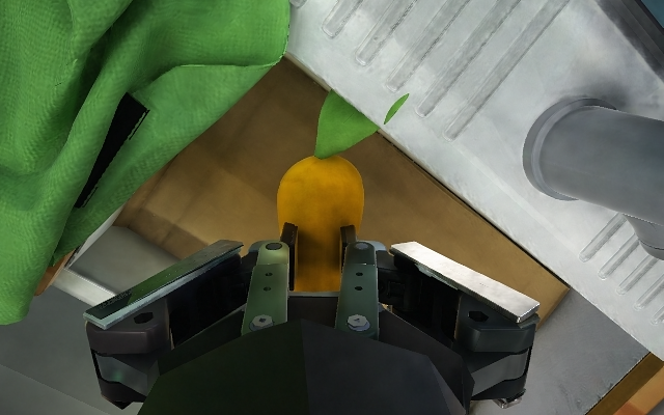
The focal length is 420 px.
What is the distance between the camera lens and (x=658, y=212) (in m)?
0.147

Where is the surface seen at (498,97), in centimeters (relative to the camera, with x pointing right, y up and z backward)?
(7.8, 5.2, -19.8)

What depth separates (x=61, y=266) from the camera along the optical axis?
199 millimetres

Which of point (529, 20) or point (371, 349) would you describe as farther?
point (529, 20)

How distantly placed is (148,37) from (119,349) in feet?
0.350

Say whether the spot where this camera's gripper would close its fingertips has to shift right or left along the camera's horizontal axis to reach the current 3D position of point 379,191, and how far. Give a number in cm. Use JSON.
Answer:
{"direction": "right", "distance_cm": 4.0}

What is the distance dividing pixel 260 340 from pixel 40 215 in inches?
4.77

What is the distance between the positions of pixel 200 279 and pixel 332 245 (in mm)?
67

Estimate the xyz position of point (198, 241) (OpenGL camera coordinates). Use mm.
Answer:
(-90, -23, -284)

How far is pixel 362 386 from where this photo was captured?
68 millimetres

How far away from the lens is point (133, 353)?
0.119 metres

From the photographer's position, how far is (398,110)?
194mm

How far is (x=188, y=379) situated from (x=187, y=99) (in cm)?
12.4

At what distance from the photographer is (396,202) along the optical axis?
310 mm

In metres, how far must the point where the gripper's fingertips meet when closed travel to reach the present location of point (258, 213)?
0.087

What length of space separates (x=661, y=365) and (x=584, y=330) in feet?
0.185

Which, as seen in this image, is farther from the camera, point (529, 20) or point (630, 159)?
point (529, 20)

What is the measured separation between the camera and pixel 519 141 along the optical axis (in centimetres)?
20.7

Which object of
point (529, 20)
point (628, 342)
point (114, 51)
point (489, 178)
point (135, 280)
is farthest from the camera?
point (628, 342)

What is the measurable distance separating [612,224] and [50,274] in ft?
0.942

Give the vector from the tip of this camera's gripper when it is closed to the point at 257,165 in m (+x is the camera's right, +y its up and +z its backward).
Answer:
(-0.043, 0.042, -0.068)

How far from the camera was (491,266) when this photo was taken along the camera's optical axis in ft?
1.114

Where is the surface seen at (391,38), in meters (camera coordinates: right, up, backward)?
(0.026, 0.073, -0.183)

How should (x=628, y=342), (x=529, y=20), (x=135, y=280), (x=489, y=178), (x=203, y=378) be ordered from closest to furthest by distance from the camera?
(x=203, y=378)
(x=529, y=20)
(x=489, y=178)
(x=135, y=280)
(x=628, y=342)

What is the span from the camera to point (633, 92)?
207 millimetres

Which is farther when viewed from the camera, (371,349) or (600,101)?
(600,101)

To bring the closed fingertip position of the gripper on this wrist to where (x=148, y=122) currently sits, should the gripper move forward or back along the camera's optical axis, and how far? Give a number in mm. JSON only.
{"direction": "back", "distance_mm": 45}
